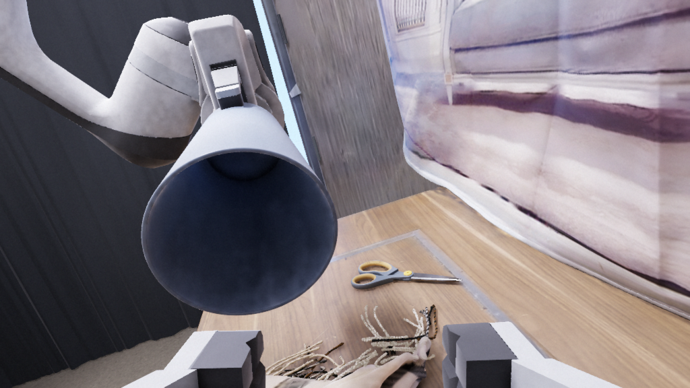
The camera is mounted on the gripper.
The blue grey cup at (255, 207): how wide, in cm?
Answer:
8.9
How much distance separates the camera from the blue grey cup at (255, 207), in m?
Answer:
0.294
